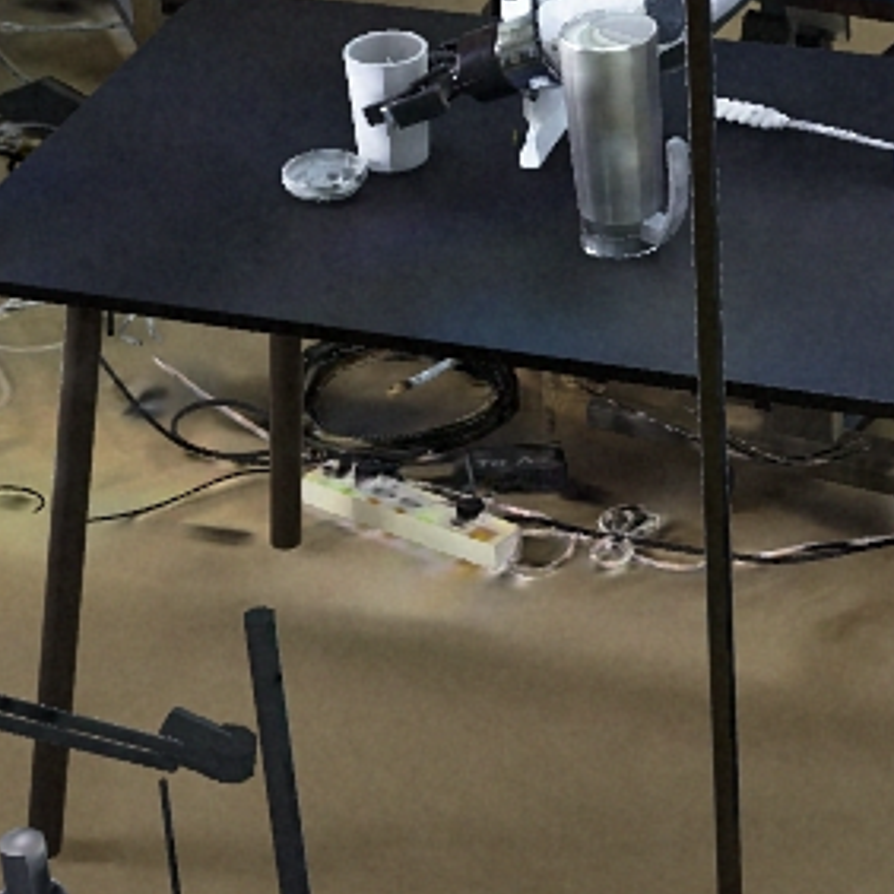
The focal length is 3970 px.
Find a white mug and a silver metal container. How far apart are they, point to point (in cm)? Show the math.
White mug: pixel (404, 55), depth ≈ 409.5 cm
Silver metal container: pixel (613, 220), depth ≈ 386.3 cm
Gap in the image plane ≈ 26.8 cm
Depth gap = 409.5 - 386.3 = 23.2 cm
Straight-line distance = √(gap in the image plane² + depth gap²) = √(26.8² + 23.2²) = 35.4 cm
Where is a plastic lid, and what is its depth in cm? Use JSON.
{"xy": [302, 179], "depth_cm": 408.0}
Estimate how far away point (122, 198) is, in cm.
407.6
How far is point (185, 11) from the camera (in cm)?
447.3
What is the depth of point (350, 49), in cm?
406.8
